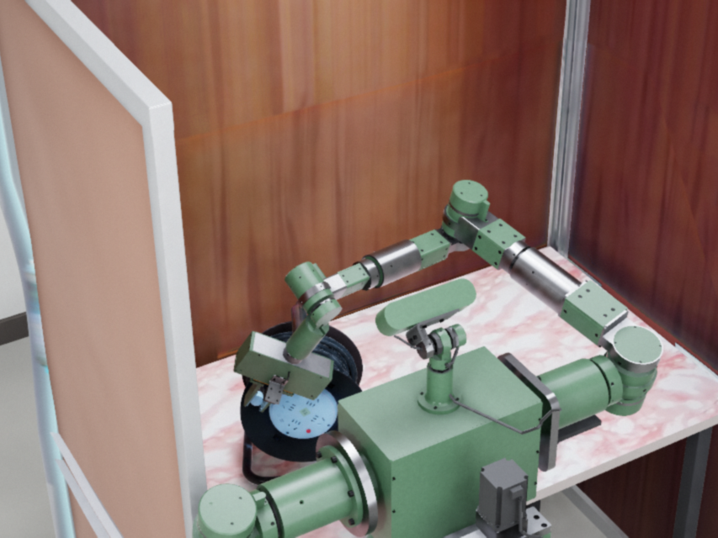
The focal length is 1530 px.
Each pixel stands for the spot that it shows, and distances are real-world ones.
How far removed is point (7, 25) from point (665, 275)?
1489 mm

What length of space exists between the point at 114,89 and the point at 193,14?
760 mm

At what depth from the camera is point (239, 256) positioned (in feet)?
10.083

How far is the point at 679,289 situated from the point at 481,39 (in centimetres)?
66.6

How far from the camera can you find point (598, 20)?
3.157 metres

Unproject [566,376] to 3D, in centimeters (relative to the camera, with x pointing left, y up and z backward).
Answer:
(-33.3, -17.3, -246.0)

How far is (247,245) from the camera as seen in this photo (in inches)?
120.84

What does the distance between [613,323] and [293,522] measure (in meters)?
0.639

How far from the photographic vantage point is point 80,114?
2.224 metres

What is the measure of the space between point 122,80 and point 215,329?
1226 millimetres

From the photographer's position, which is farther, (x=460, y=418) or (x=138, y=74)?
(x=460, y=418)

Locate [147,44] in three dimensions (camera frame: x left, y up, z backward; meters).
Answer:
(0.376, 0.400, -2.717)

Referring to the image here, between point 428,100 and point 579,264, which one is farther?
point 579,264

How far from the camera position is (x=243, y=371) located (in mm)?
2597

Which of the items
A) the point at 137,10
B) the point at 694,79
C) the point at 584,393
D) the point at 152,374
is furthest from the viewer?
the point at 694,79

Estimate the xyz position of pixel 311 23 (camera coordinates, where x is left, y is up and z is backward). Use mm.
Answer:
(88, 461, -2869)

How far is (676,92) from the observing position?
3.011 metres

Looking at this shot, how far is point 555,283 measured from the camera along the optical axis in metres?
2.546

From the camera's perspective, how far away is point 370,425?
229.4 cm

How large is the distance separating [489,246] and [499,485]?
0.541 m

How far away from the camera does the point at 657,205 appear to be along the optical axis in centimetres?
317.2

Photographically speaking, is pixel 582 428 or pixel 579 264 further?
pixel 579 264

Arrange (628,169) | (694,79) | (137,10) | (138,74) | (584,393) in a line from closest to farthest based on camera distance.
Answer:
(138,74) < (584,393) < (137,10) < (694,79) < (628,169)
